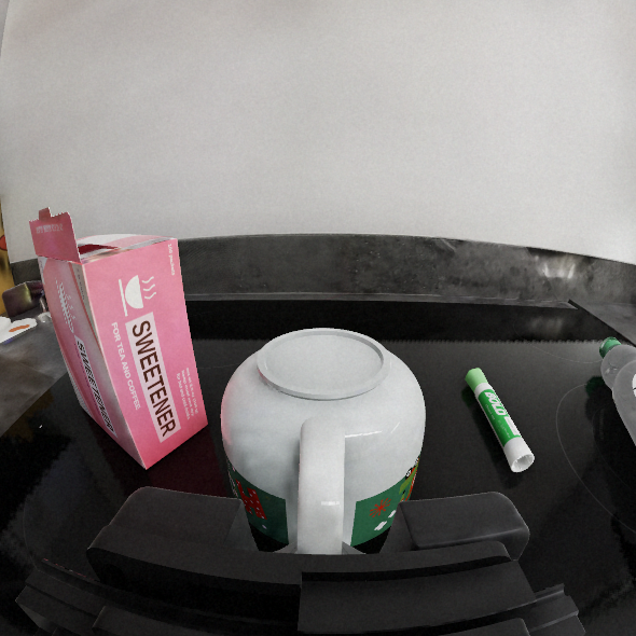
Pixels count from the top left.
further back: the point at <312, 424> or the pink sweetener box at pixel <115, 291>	pink sweetener box at pixel <115, 291>
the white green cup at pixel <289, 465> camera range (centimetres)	13.4
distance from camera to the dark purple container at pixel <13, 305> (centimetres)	49.2
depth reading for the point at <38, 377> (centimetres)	30.9
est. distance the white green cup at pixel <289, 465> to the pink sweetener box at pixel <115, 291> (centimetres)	13.1
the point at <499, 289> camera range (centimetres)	55.4
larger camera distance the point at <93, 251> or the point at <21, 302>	point at <21, 302>
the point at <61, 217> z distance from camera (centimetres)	14.0
